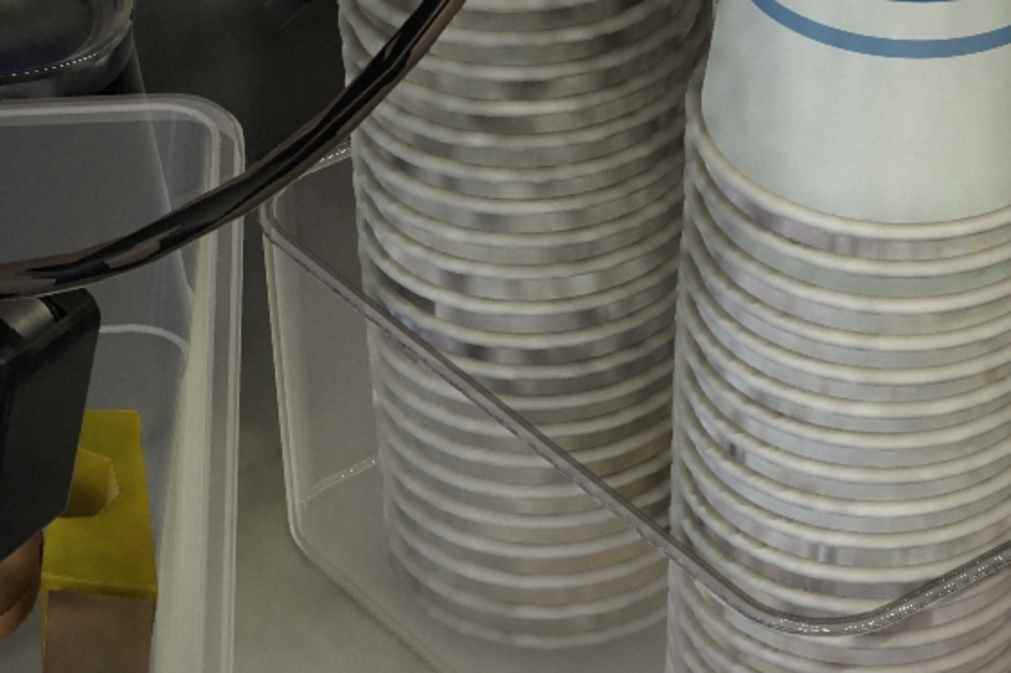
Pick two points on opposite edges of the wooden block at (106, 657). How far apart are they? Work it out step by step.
Real span ≈ 2.6 cm
Opposite edges: (43, 654), (149, 660)
Span in the image = √((149 − 43)² + (660 − 654)²) = 106 px
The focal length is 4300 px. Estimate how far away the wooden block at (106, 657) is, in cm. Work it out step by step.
Distance = focal length × real span / span in the image = 4300 × 2.6 / 106 = 105.5 cm
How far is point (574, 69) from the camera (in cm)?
97.4
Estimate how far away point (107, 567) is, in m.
1.066
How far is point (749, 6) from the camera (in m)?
0.881
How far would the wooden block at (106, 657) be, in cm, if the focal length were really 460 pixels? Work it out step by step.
Distance = focal length × real span / span in the image = 460 × 2.6 / 106 = 11.3 cm
